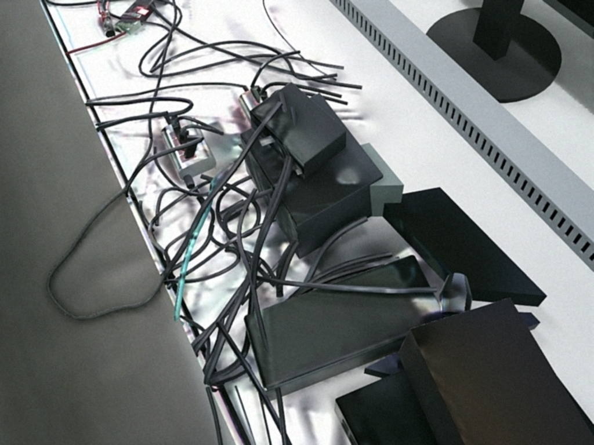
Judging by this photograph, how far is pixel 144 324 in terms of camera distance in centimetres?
60.2

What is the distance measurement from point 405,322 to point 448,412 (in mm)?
122

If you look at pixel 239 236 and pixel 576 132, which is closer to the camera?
pixel 239 236

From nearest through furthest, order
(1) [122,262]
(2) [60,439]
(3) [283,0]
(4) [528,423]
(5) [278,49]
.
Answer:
(4) [528,423]
(2) [60,439]
(1) [122,262]
(5) [278,49]
(3) [283,0]

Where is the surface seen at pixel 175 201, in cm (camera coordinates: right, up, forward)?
(-15.3, 2.6, 67.9)

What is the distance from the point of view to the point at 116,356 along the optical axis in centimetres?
58.5

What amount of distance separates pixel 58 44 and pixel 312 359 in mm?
660

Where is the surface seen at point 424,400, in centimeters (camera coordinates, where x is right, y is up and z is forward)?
(11.6, -16.2, 49.0)

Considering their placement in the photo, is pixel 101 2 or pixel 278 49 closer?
pixel 278 49

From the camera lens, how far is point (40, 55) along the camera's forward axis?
85.3 cm

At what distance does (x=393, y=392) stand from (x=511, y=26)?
0.526 meters

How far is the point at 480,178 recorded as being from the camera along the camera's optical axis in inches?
27.18

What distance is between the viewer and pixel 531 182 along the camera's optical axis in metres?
0.638

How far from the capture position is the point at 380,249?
2.114ft

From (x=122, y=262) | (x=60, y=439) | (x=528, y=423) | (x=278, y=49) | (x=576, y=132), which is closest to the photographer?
(x=528, y=423)

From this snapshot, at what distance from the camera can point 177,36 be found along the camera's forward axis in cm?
87.3

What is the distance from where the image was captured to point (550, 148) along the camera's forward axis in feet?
2.325

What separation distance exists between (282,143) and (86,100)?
1.183ft

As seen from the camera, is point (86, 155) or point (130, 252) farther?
point (86, 155)

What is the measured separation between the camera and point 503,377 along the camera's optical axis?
448mm

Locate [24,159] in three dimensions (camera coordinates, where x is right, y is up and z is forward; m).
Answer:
(-0.375, 0.086, 0.742)

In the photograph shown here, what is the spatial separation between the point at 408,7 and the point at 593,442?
69.4 centimetres

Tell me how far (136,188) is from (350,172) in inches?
11.42
